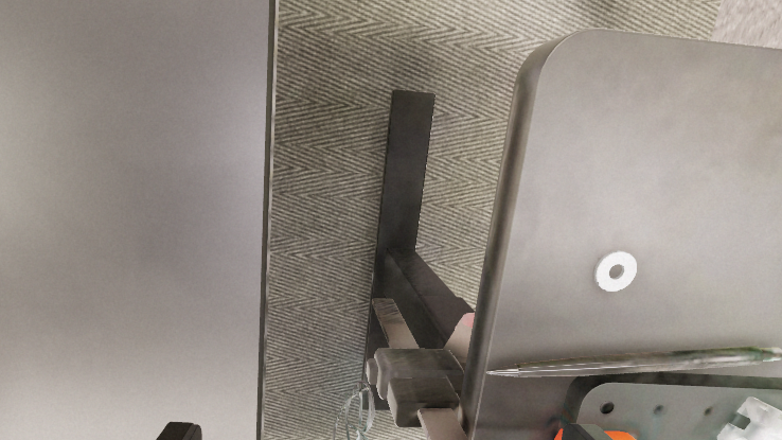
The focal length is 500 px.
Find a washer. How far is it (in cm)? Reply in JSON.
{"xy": [601, 281], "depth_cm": 22.0}
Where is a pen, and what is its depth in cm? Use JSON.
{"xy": [649, 358], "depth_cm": 22.8}
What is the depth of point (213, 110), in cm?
20.8
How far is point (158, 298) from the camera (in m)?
0.232
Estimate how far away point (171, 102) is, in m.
0.206
